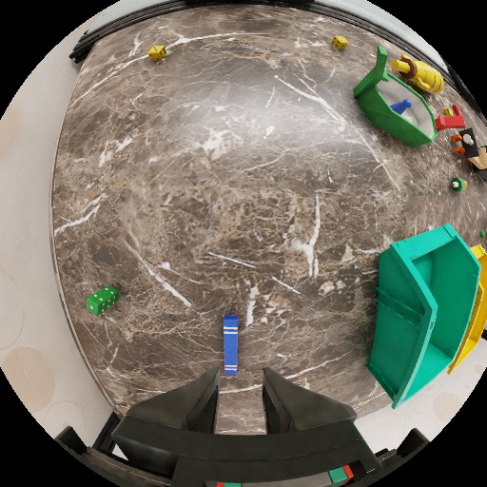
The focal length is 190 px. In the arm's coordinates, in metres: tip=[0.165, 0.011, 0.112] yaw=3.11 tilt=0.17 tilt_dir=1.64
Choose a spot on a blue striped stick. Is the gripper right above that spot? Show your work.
Blue striped stick: at (232, 346)
Where the gripper would land: (241, 329)
Gap right in the image ~ -0.009 m
Gap up in the image ~ -0.014 m
Image right, in the arm's axes = (cos(yaw), sin(yaw)) = (cos(3.11), sin(3.11)) = (-1.000, 0.032)
Image up, in the arm's axes = (-sin(yaw), cos(yaw)) = (-0.032, -1.000)
Move = gap right * image right + gap up * image up = -0.009 * (-1.000, 0.032) + (-0.014) * (-0.032, -1.000) = (0.009, 0.014) m
Goal = tip + move = (0.165, 0.011) + (0.009, 0.014) = (0.174, 0.025) m
Length of the move = sqrt(0.009**2 + 0.014**2) = 0.017 m
Lined up (within 0.02 m)? 0.017 < 0.02, so yes
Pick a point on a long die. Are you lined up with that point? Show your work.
Long die: at (108, 293)
Where the gripper would land: (241, 329)
Gap right in the image ~ -0.124 m
Gap up in the image ~ 0.034 m
Image right, in the arm's axes = (cos(yaw), sin(yaw)) = (cos(3.11), sin(3.11)) = (-1.000, 0.032)
Image up, in the arm's axes = (-sin(yaw), cos(yaw)) = (-0.032, -1.000)
Move = gap right * image right + gap up * image up = -0.124 * (-1.000, 0.032) + 0.034 * (-0.032, -1.000) = (0.123, -0.038) m
Goal = tip + move = (0.165, 0.011) + (0.123, -0.038) = (0.288, -0.027) m
Length of the move = sqrt(0.123**2 + (-0.038)**2) = 0.129 m
Lined up (within 0.02 m)? 0.129 >= 0.02, so no
